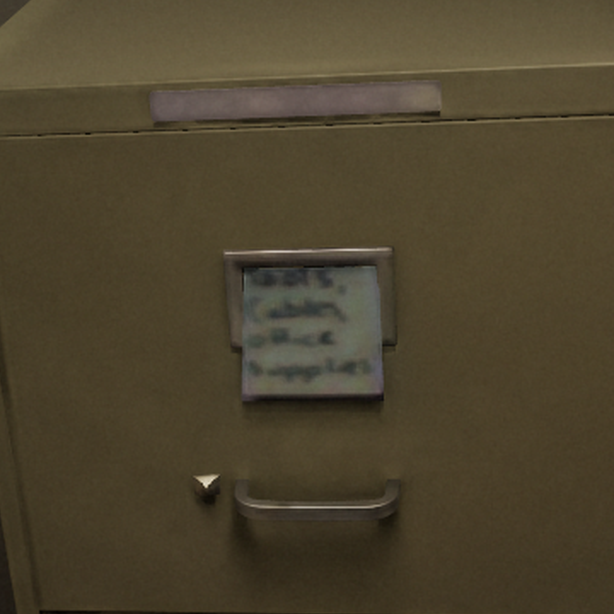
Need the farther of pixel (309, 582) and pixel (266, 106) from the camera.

pixel (309, 582)

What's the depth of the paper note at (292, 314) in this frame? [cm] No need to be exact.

76 centimeters

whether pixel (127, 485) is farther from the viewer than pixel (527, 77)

yes

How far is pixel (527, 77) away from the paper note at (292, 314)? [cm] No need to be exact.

17 centimeters

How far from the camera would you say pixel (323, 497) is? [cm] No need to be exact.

81 centimeters

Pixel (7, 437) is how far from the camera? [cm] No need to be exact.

81 centimeters

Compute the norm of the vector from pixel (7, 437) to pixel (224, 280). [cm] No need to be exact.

17 centimeters

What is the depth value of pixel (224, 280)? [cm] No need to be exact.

76 centimeters

